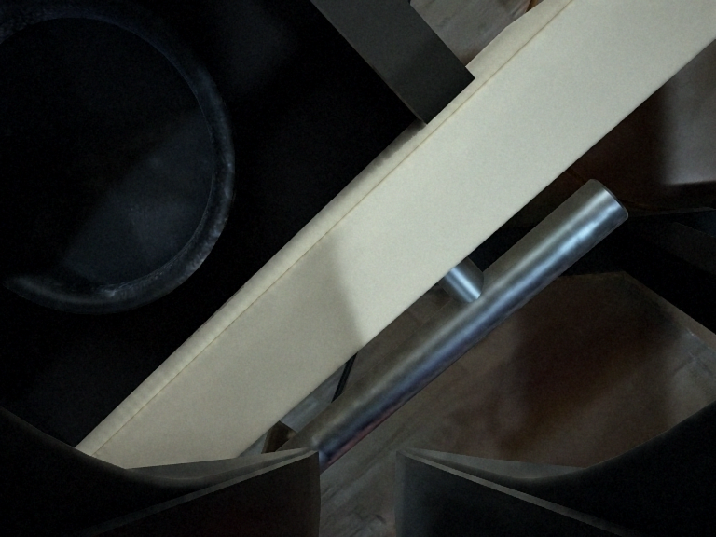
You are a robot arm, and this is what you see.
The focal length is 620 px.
1. What's the camera depth reading for pixel (350, 153)? Don't use digits.
one hundred eighty millimetres
2. What's the camera depth reading for pixel (354, 121)? Don't use digits.
one hundred seventy-eight millimetres
3. What's the camera depth reading for pixel (229, 17)? Don't use digits.
one hundred seventy-three millimetres
4. What's the camera depth reading for pixel (432, 164)? Don't use digits.
ninety-four millimetres
5. What's the camera depth reading for pixel (39, 298)? Don't use digits.
one hundred sixty-nine millimetres
